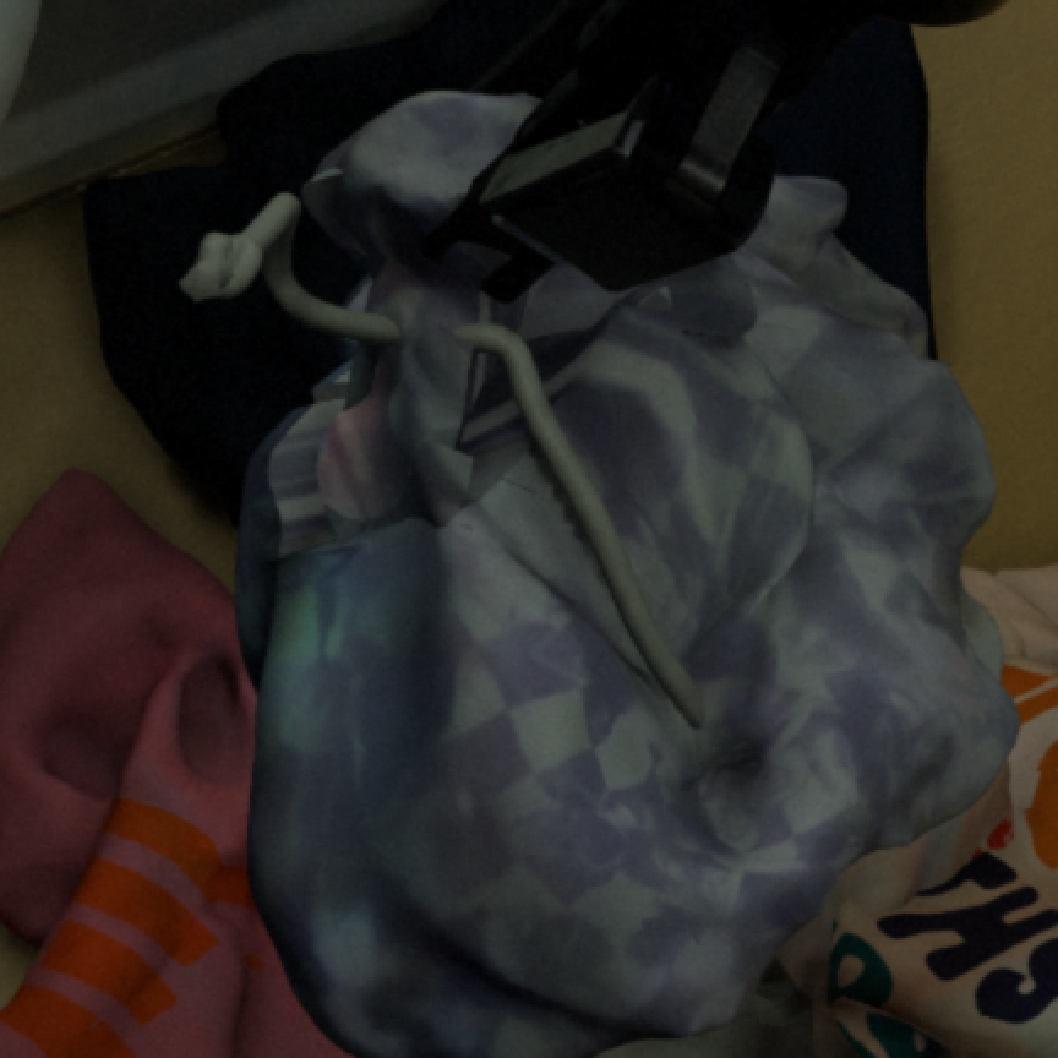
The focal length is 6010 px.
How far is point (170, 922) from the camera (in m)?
1.508
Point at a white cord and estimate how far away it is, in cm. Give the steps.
Position in the image: (569, 461)
Endpoints: (480, 323), (705, 707)
Size in the image = sqrt((705 - 480)^2 + (707 - 323)^2) = 445 px
True size ≈ 9.0 cm
Distance = focal length * true size / size in the image = 6010 * 9.0 / 445 = 121.6 cm
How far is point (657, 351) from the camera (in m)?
1.172
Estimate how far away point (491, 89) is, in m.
1.187
